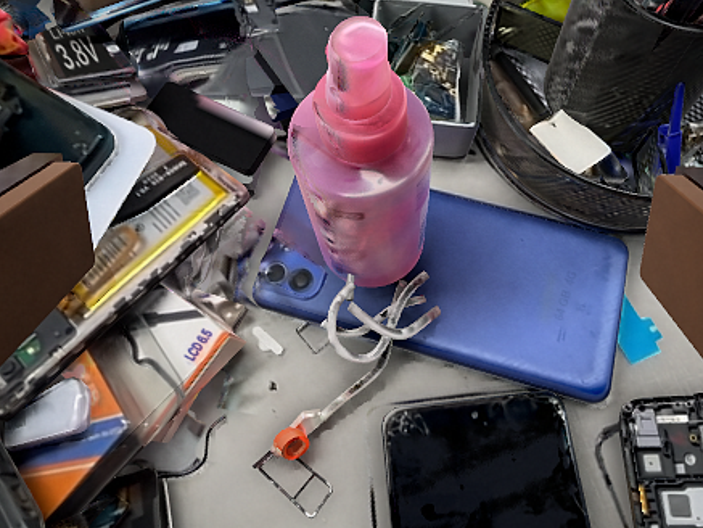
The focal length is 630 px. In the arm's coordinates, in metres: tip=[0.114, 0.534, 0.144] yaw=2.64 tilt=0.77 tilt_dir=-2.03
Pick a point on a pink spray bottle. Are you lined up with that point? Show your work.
Pink spray bottle: at (365, 200)
Spot straight below the gripper: (394, 388)
Error right in the image: about -0.008 m
Error up in the image: about 0.045 m
Image right, in the arm's axes = (cos(yaw), sin(yaw)) = (cos(2.64), sin(2.64)) = (-0.877, 0.481)
Image up, in the arm's axes = (-sin(yaw), cos(yaw)) = (-0.481, -0.877)
Move = error right * image right + error up * image up = -0.008 * (-0.877, 0.481) + 0.045 * (-0.481, -0.877) = (-0.015, -0.043) m
New position = tip + move = (0.114, 0.534) + (-0.015, -0.043) = (0.099, 0.491) m
Distance to move = sqrt((-0.015)^2 + (-0.043)^2) = 0.046 m
Lined up (within 0.02 m)? 0.046 >= 0.02, so no
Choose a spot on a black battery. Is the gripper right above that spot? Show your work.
Black battery: at (82, 47)
Spot straight below the gripper: (394, 388)
Error right in the image: about -0.147 m
Error up in the image: about 0.146 m
Image right, in the arm's axes = (cos(yaw), sin(yaw)) = (cos(2.64), sin(2.64)) = (-0.877, 0.481)
Image up, in the arm's axes = (-sin(yaw), cos(yaw)) = (-0.481, -0.877)
Move = error right * image right + error up * image up = -0.147 * (-0.877, 0.481) + 0.146 * (-0.481, -0.877) = (0.059, -0.199) m
New position = tip + move = (0.114, 0.534) + (0.059, -0.199) = (0.173, 0.335) m
Distance to move = sqrt(0.059^2 + (-0.199)^2) = 0.208 m
Lined up (within 0.02 m)? 0.208 >= 0.02, so no
